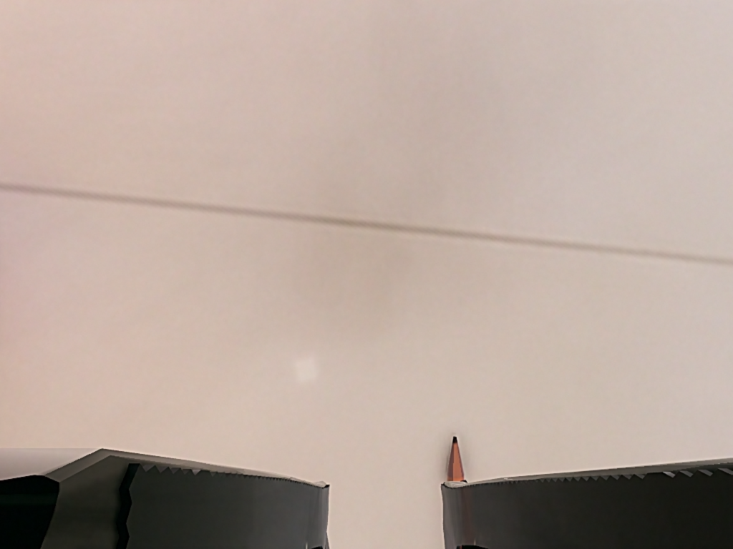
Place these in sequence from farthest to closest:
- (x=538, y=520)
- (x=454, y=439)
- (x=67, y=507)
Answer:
1. (x=454, y=439)
2. (x=538, y=520)
3. (x=67, y=507)

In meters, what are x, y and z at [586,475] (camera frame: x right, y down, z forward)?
(0.017, 0.015, 0.031)

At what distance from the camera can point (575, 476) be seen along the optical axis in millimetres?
32

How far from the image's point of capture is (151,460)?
1.9cm

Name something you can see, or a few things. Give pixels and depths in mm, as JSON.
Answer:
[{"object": "pencil", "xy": [456, 462], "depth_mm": 181}]

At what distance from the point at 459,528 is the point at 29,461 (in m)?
0.064

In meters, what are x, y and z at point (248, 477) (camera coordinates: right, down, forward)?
(-0.009, 0.015, 0.031)

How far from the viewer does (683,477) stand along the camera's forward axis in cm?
2.1

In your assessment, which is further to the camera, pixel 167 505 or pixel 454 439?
pixel 454 439

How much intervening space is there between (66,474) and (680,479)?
0.092ft

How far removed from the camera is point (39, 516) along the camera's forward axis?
1.5 centimetres

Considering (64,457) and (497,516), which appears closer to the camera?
(64,457)

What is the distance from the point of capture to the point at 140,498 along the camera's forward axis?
1.7 centimetres

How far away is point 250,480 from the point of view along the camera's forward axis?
3.1 cm

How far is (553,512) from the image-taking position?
0.034 m

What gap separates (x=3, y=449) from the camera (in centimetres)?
1.6
